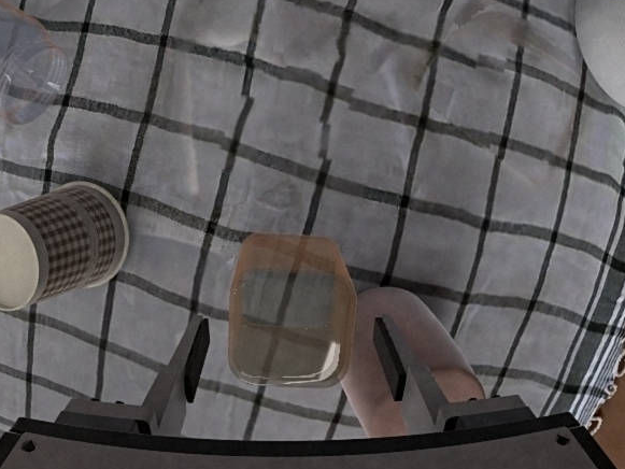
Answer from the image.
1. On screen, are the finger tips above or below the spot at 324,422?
Above
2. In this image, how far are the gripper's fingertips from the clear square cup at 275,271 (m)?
0.03 metres
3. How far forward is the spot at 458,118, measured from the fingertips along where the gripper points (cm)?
11 centimetres
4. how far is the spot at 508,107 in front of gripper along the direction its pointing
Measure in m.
0.11 metres
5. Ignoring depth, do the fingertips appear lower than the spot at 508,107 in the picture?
Yes
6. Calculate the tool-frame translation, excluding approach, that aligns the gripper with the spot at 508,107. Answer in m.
Right by 0.15 metres, then up by 0.10 metres
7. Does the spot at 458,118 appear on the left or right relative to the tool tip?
Right
